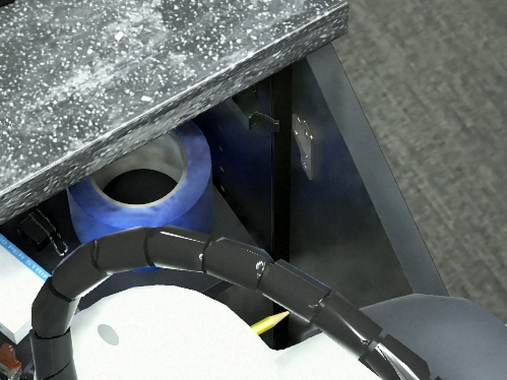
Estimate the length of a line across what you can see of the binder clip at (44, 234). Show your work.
Physical size ~ 2.5 cm
Opposite edges: (32, 247), (54, 225)
Size in pixels = sqrt((54 - 32)**2 + (247 - 225)**2) = 31 px
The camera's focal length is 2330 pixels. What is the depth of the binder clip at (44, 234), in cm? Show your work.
Distance = focal length * physical size / size in pixels = 2330 * 2.5 / 31 = 187.9 cm
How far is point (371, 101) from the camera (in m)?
2.40
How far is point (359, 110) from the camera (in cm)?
144.6
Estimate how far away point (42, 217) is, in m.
1.79
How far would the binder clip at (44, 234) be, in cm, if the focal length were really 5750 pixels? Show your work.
Distance = focal length * physical size / size in pixels = 5750 * 2.5 / 31 = 463.7 cm
